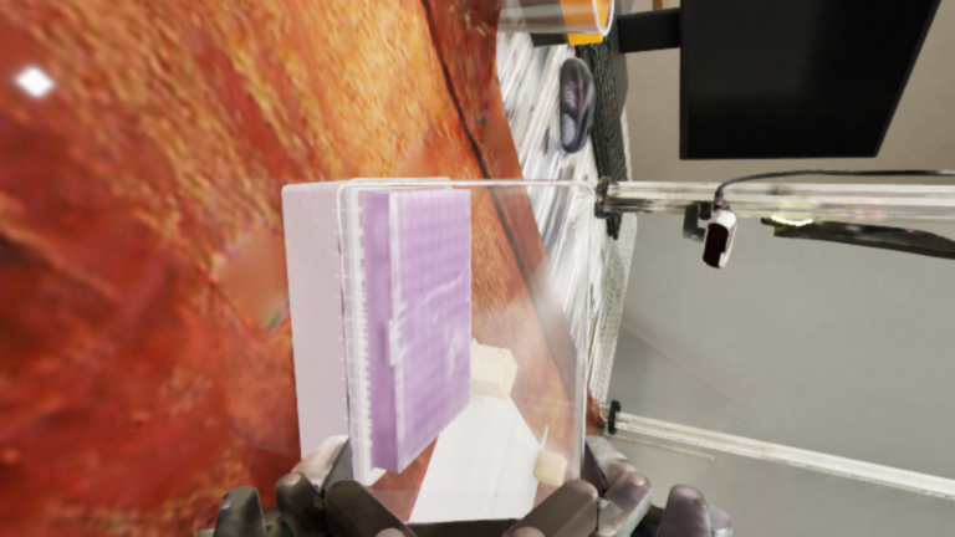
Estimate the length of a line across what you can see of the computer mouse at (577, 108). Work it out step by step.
Physical size ~ 10.1 cm
Edge pixels: (577, 58), (577, 152)
Apparent size = 152 - 58 = 94 px
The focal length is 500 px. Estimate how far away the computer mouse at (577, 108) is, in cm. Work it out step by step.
Depth = focal length * physical size / apparent size = 500 * 10.1 / 94 = 53.7 cm
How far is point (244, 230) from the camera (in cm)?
19.5
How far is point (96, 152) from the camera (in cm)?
14.7
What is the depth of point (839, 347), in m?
0.960
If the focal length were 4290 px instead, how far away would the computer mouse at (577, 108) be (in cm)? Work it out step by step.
Depth = focal length * physical size / apparent size = 4290 * 10.1 / 94 = 460.9 cm
